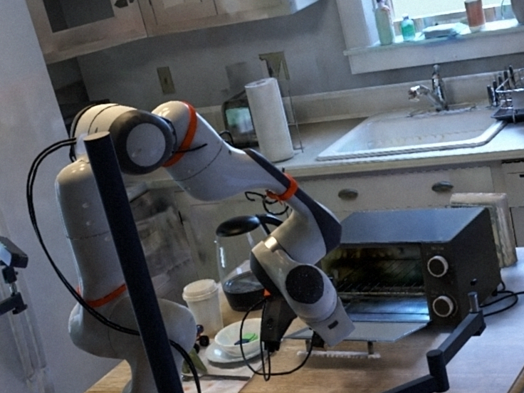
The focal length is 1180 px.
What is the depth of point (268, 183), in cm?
208.3
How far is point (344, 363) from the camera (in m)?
2.54
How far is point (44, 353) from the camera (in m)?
3.75
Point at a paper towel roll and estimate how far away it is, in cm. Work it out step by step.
Location: (270, 95)
Edge pixels: (259, 79), (280, 162)
Span in the image = sqrt((280 - 259)**2 + (162 - 79)**2) = 86 px
True span ~ 30.1 cm
Distance = focal length * true span / span in the image = 1180 * 30.1 / 86 = 413.0 cm
